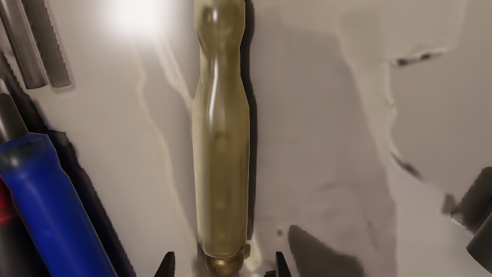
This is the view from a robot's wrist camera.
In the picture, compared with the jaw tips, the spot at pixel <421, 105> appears higher.
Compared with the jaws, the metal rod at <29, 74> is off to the left.
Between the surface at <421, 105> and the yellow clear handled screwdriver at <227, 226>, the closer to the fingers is the yellow clear handled screwdriver at <227, 226>.
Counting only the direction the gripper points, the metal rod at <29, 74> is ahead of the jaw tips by 2.7 centimeters.
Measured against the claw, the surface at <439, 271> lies right.
